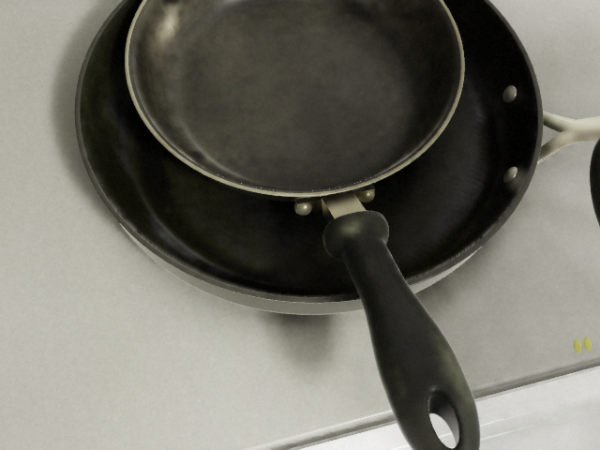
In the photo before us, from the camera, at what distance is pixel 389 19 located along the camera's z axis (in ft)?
1.571

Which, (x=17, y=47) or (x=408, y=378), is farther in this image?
(x=17, y=47)

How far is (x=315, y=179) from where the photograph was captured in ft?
1.409

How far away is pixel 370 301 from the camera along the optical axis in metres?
0.323

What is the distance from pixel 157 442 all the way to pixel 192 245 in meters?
0.109

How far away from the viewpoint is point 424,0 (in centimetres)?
45.5

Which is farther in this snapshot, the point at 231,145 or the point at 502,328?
the point at 231,145

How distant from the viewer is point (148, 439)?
0.365 m

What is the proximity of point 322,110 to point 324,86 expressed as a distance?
0.71 inches

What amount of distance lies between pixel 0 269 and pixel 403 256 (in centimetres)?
22.6

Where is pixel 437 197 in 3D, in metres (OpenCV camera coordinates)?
(0.081, -0.016, 0.432)

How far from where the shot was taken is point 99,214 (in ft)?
1.399

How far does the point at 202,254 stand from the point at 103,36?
0.148m

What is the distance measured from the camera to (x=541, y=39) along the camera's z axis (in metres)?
0.501

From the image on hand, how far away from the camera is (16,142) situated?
0.450m

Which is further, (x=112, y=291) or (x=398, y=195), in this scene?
(x=398, y=195)

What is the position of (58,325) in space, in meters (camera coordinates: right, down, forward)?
(-0.130, 0.054, 0.393)
